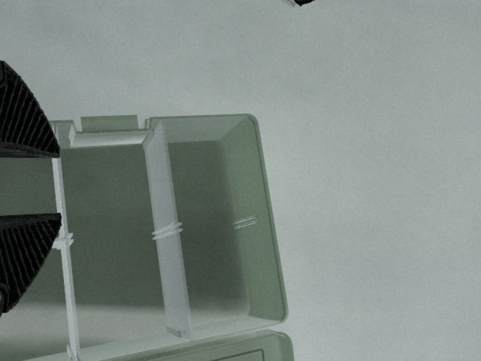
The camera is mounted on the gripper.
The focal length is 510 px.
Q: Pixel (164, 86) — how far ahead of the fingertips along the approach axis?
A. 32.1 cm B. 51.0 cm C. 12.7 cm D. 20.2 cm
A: C
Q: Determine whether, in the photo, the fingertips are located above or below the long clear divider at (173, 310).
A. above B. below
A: A
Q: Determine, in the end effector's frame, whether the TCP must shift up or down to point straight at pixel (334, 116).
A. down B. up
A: B
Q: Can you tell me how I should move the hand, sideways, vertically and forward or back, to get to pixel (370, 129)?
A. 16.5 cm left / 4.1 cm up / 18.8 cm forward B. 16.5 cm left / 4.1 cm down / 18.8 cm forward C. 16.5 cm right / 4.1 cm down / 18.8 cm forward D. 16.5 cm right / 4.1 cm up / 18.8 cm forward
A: D
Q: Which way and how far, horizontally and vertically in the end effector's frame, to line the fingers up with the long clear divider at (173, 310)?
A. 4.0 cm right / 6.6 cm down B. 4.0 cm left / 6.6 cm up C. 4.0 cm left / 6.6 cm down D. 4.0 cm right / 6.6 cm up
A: A
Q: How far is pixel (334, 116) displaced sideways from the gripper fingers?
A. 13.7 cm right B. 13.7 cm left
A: A
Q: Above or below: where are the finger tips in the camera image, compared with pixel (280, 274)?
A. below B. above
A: B
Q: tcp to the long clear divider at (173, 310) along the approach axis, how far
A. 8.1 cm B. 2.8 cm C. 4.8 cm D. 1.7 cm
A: A
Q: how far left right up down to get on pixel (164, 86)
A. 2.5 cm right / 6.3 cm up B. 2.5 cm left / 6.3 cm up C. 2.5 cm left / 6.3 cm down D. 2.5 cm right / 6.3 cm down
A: A
